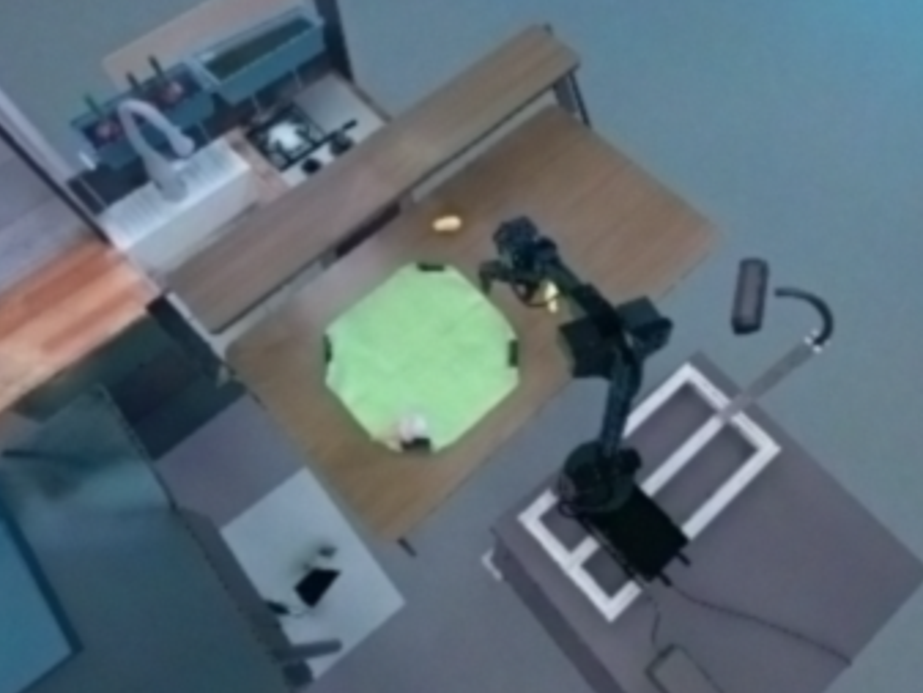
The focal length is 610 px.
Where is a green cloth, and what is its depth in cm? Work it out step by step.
Location: (445, 371)
Endpoints: (353, 415), (488, 301)
Apparent span = sqrt((488 - 353)^2 + (415 - 301)^2) = 177 px
Real span ≈ 29.2 cm
Distance from the camera = focal length * real span / apparent span = 610 * 29.2 / 177 = 100.6 cm
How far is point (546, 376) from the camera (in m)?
0.992
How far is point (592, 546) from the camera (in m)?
0.912
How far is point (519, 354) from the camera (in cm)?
100.6
